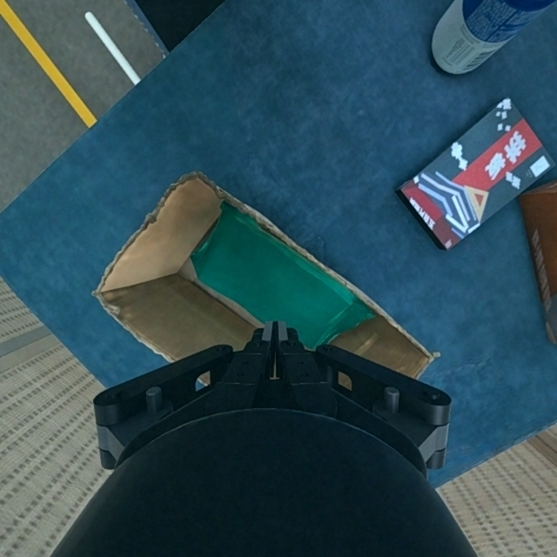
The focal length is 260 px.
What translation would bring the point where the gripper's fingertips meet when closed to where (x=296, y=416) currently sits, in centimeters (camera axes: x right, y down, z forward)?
(0.5, -1.7, -12.9)

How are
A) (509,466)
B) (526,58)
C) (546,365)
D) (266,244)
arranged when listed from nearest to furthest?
(266,244)
(526,58)
(546,365)
(509,466)

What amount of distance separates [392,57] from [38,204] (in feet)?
1.52

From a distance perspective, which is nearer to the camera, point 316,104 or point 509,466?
point 316,104

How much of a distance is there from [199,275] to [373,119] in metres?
0.27

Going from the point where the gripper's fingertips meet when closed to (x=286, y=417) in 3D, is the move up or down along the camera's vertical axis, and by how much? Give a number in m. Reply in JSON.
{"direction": "up", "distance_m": 0.017}

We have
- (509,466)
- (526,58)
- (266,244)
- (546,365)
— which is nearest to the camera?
(266,244)

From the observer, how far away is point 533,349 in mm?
351

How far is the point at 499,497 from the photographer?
65.0 centimetres

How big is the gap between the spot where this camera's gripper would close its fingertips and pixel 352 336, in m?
0.17

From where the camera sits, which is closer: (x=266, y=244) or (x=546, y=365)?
(x=266, y=244)

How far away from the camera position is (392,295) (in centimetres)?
34.2

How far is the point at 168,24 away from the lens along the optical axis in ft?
1.38

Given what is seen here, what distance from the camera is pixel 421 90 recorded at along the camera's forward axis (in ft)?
0.96

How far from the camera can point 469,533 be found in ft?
1.96

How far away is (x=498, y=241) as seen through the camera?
12.79 inches

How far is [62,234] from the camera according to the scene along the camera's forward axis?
1.108 ft

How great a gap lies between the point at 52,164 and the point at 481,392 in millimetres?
648

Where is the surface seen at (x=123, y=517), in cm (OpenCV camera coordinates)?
(-1.9, 2.9, 3.1)

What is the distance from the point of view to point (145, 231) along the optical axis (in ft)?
0.61

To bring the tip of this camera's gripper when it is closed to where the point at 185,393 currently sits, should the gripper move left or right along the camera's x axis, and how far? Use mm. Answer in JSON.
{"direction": "left", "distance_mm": 36}

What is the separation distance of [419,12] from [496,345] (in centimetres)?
41.3

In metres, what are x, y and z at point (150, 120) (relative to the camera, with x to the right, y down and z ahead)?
(-0.154, -0.189, 0.308)

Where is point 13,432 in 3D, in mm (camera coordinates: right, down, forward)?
(-585, 339, 567)

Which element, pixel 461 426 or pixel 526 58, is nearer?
pixel 526 58

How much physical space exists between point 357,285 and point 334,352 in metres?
0.23

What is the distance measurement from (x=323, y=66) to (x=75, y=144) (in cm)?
31.1
